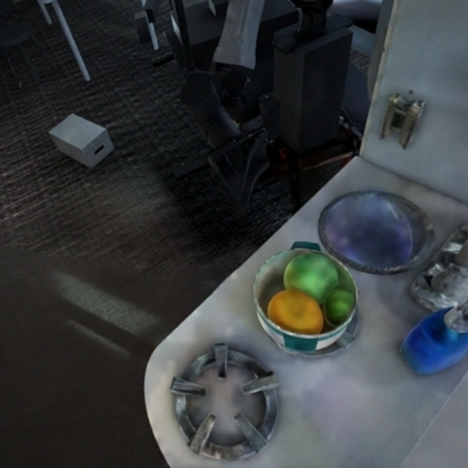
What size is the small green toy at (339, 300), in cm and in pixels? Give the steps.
Physical span ≈ 5.4 cm
Opposite edges: (328, 323), (347, 285)
Apparent span = sqrt((347 - 328)^2 + (323 - 285)^2) = 42 px
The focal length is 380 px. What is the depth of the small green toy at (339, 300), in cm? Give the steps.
Distance = focal length * physical span / apparent span = 380 * 5.4 / 42 = 48.9 cm
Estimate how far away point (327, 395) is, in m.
0.475
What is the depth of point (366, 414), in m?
0.454
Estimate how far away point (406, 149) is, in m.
0.612
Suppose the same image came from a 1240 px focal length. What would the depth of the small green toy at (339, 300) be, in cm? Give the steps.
Distance = focal length * physical span / apparent span = 1240 * 5.4 / 42 = 159.4 cm
